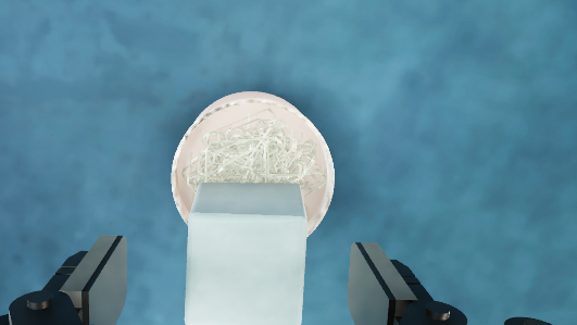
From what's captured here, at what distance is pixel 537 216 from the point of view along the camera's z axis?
241mm

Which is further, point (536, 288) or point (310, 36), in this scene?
point (536, 288)

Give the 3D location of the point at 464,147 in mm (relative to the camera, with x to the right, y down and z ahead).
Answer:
(77, -7, 230)

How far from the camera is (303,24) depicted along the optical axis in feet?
0.692

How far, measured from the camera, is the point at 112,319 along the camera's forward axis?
0.442 feet

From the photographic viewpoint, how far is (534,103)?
228 mm

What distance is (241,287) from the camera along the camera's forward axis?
157 mm

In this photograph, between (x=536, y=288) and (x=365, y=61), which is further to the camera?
(x=536, y=288)

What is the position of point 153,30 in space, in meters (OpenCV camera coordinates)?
(-0.056, -0.055, 0.206)

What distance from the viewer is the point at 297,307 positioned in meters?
0.160

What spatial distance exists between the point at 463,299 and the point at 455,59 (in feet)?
0.365

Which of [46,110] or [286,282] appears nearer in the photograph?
[286,282]

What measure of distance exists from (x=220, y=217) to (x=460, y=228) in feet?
0.434

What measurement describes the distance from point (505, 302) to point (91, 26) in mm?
225

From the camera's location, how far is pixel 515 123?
0.754ft

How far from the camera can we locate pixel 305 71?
216mm

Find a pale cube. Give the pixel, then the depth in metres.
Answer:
(254, 226), 0.153 metres

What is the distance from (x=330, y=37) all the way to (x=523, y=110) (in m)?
0.090

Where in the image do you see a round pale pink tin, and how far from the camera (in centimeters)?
(284,151), 18.5 centimeters
